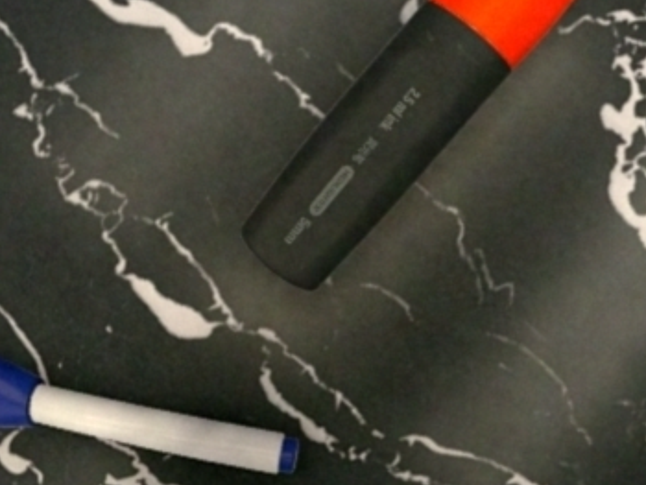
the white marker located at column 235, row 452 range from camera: 16.0 cm
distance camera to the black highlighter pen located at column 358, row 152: 15.3 cm
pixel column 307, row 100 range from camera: 16.8 cm
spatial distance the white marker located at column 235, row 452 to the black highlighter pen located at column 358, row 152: 7.9 cm
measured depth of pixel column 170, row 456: 17.2 cm
